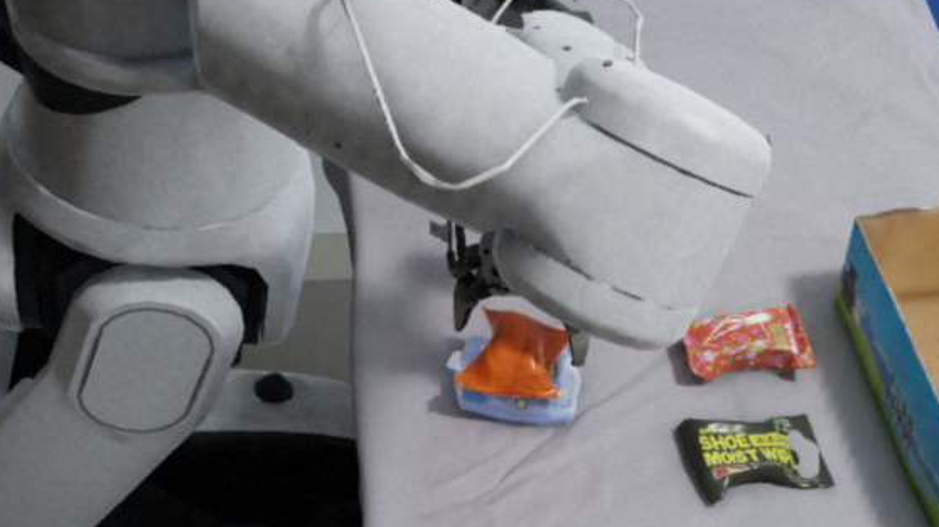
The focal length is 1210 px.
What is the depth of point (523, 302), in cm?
115.1
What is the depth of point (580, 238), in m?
0.517
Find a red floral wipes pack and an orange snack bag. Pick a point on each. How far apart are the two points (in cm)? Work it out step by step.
Red floral wipes pack: pixel (789, 346), depth ≈ 110.3 cm
Orange snack bag: pixel (504, 366), depth ≈ 101.2 cm
Gap across the image ≈ 25.1 cm
Depth gap = 110.3 - 101.2 = 9.1 cm
Distance = √(gap across the image² + depth gap²) = √(25.1² + 9.1²) = 26.7 cm
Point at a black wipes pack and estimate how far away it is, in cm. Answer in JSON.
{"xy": [725, 452], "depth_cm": 103.4}
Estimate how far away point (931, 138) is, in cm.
139.5
